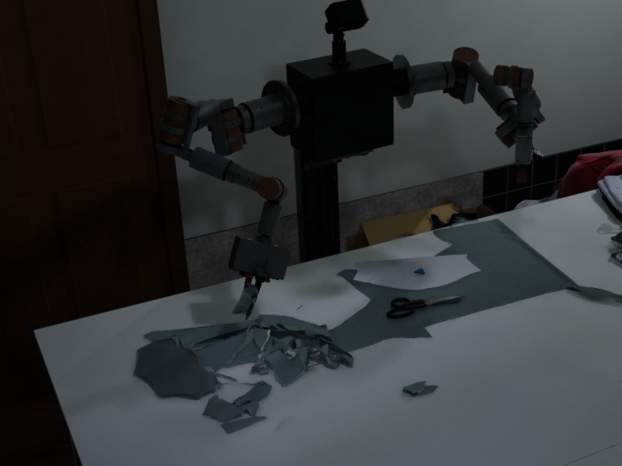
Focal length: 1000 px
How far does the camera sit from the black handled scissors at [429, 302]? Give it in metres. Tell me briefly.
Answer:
2.76 metres or so.
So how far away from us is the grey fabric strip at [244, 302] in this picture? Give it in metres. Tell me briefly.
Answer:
Maybe 2.55 metres.
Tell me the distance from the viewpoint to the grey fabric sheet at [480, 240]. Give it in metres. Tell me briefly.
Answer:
Maybe 3.09 metres.
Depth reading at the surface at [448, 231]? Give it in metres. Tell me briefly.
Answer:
About 3.16 metres.
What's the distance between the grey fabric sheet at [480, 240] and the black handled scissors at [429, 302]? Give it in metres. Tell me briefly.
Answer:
It comes to 0.42 metres.
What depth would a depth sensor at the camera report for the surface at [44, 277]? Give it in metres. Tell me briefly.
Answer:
About 3.74 metres.
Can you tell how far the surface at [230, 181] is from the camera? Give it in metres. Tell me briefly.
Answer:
I'd estimate 2.56 metres.
